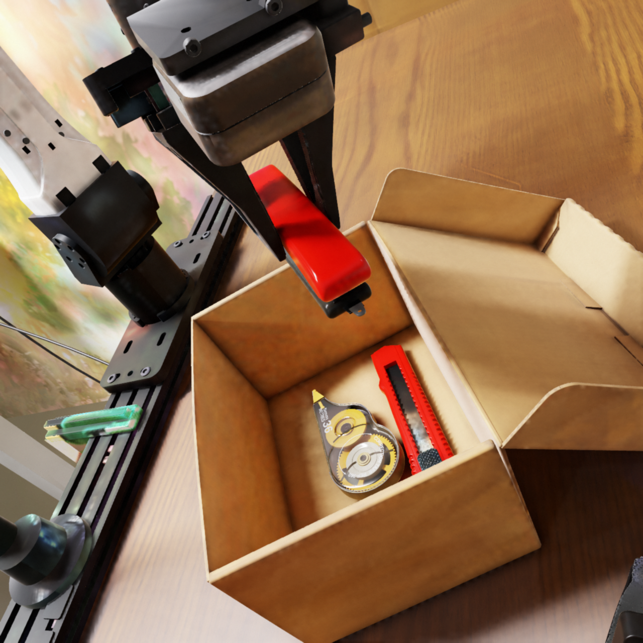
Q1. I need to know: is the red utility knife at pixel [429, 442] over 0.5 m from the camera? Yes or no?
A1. No.

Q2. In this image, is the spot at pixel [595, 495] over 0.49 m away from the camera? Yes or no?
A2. No.

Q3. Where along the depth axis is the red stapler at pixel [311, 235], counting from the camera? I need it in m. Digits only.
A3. 0.247

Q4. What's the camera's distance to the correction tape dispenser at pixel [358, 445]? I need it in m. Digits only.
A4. 0.358

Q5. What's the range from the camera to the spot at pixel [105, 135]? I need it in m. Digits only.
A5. 1.147

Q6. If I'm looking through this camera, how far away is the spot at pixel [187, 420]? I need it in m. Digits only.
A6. 0.472

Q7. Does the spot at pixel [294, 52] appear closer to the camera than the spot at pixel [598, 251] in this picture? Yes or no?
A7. Yes.

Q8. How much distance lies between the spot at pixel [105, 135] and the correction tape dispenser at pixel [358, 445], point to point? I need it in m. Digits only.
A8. 1.017

